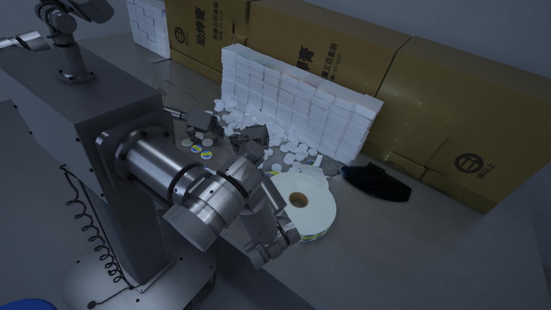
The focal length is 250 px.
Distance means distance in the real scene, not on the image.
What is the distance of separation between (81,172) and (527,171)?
5.148 feet

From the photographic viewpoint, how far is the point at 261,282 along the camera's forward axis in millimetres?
1539

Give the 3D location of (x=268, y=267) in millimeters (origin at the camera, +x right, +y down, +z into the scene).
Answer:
(-23, 387, 867)

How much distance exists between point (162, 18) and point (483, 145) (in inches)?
79.51

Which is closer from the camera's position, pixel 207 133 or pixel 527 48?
pixel 207 133

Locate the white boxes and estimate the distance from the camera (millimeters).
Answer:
[146, 22], 1851 millimeters

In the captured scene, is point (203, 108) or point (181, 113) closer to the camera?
point (181, 113)

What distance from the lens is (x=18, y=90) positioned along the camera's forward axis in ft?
1.687

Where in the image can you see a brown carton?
(500, 139)

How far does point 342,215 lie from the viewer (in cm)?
108.7

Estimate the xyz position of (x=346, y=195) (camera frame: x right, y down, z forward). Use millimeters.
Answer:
(333, 190, 1176)

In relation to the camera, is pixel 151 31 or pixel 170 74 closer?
pixel 170 74

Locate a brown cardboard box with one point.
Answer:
(421, 172)

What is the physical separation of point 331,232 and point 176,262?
710 mm

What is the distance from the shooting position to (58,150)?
579mm

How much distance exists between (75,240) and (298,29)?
1796 mm

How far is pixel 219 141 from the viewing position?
125.5 cm

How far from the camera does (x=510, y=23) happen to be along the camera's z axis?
1460 millimetres

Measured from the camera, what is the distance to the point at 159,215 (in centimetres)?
130.3

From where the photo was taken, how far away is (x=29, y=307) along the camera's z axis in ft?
2.961
